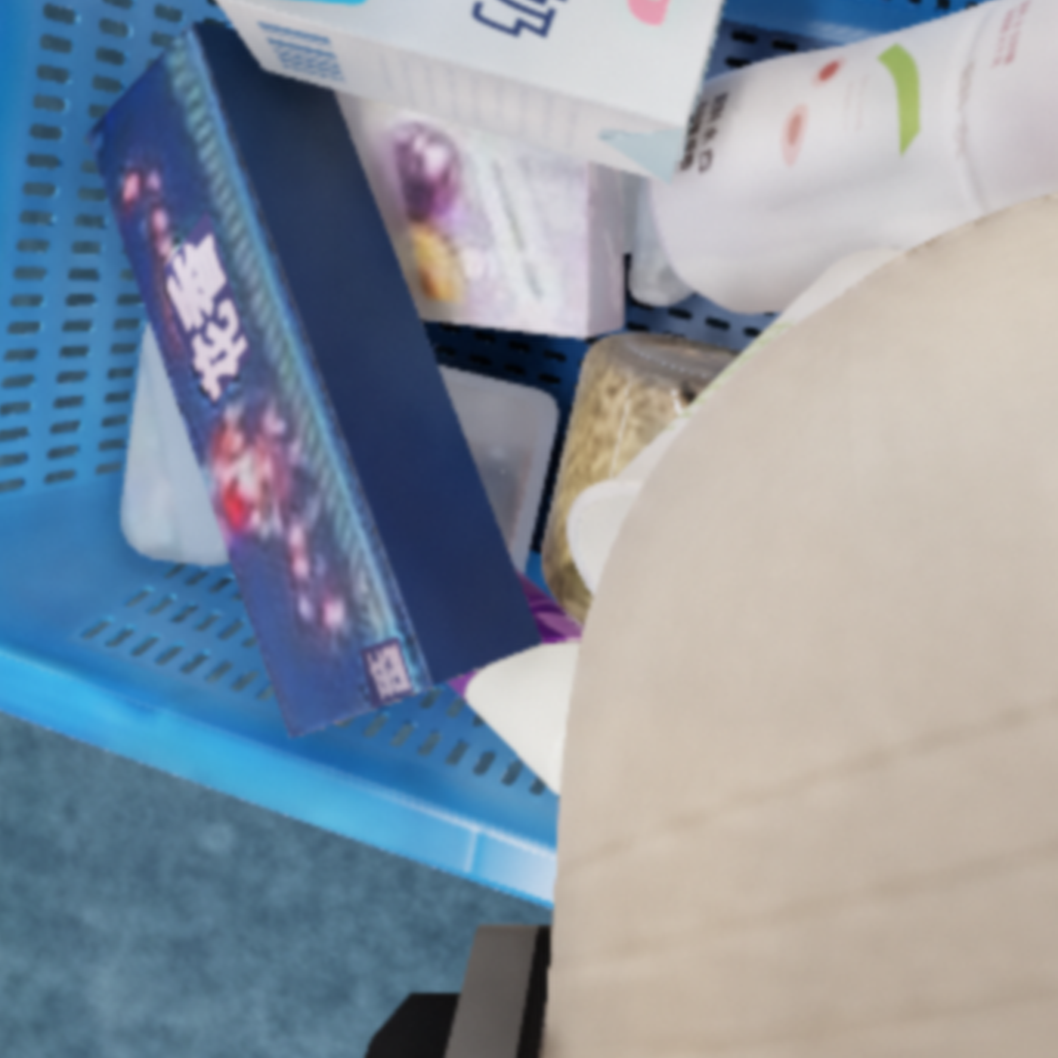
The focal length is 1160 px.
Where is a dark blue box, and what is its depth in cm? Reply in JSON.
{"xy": [221, 264], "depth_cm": 27.9}
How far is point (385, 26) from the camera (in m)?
0.248
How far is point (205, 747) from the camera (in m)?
0.289
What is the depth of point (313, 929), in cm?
42.3
